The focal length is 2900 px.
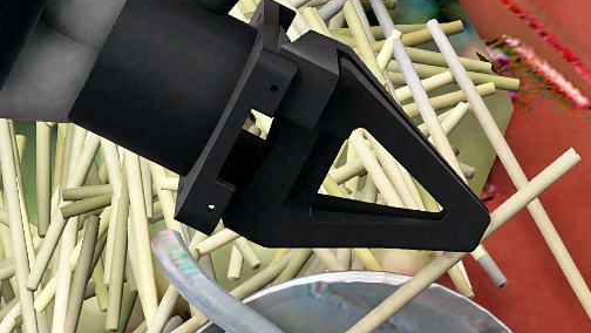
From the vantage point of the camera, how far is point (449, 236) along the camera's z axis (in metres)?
0.995

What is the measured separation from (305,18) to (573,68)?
114 millimetres

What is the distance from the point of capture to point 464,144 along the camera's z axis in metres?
1.188

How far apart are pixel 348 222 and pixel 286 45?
6.6 cm

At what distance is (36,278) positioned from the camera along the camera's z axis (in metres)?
1.164

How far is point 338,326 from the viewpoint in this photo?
113.5cm

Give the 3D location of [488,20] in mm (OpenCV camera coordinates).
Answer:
(82, -62, 1226)

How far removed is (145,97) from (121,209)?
212mm

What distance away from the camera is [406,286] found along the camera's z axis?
100.5 cm

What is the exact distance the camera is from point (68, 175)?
119.7 cm

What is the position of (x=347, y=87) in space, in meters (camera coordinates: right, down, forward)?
(0.017, -0.026, 0.964)

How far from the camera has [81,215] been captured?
119.0 centimetres

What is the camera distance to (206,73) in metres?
0.963

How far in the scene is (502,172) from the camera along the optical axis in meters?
1.187

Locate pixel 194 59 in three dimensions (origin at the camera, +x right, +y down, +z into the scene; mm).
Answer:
(-34, -36, 963)
